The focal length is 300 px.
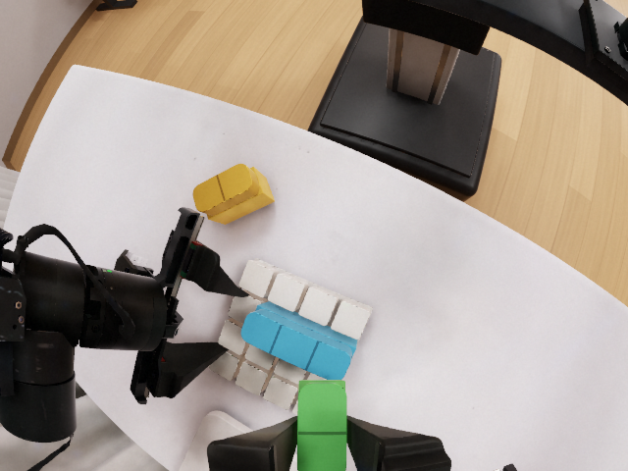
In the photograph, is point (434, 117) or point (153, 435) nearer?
point (153, 435)

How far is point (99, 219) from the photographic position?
1.157 feet

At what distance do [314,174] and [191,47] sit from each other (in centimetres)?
151.5

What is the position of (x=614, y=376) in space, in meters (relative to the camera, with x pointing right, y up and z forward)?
(0.381, -0.178, 0.208)

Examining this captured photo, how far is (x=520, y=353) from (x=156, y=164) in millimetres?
482

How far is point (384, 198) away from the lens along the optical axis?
0.287m

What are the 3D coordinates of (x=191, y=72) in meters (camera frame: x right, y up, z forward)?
(-0.614, 0.822, 1.262)

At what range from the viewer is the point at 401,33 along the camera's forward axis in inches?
21.49

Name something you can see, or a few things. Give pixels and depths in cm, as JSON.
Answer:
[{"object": "yellow block", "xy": [235, 198], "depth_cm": 25.8}, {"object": "green block", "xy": [322, 446], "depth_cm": 13.6}]

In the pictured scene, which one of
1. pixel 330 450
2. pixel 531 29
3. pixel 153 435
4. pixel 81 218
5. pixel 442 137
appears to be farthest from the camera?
pixel 442 137

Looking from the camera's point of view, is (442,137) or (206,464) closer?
(206,464)

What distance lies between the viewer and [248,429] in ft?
0.902

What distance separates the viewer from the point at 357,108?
0.813 meters

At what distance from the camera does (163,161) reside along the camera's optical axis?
0.340m

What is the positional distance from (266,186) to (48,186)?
1.490 feet

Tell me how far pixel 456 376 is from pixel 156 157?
434 millimetres

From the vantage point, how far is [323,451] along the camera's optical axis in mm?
135

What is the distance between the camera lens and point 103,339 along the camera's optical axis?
0.482 feet
